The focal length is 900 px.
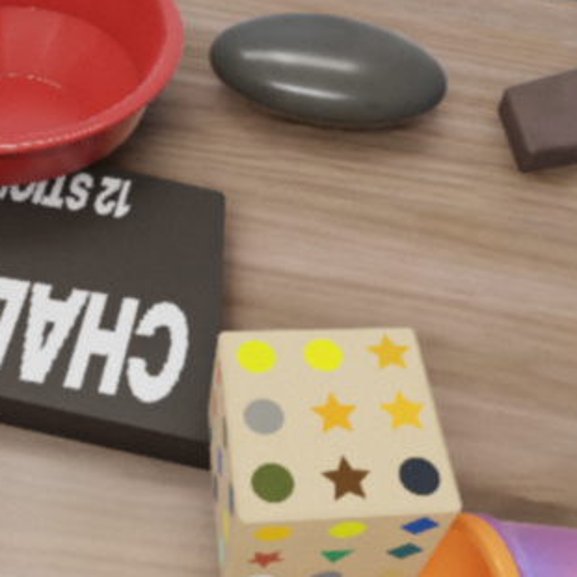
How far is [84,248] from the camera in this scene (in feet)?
1.140

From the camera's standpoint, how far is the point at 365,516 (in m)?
0.243

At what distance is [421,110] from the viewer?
42.9cm

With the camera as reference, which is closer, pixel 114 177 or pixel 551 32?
pixel 114 177

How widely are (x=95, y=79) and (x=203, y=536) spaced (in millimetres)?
228

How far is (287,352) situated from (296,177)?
163 mm

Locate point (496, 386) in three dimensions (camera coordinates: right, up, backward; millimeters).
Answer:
(82, -38, -359)

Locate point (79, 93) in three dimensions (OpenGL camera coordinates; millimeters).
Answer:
(-101, 93, -424)

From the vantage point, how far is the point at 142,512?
0.305m

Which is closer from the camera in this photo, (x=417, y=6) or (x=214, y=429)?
(x=214, y=429)

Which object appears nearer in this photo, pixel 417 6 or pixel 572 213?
pixel 572 213

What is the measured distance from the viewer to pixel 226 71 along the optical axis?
1.387ft

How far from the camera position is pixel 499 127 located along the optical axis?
0.461m

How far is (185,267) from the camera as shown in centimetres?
34.9

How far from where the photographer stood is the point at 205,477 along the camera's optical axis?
0.317m

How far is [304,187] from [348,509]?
202 mm

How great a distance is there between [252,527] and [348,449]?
0.035 m
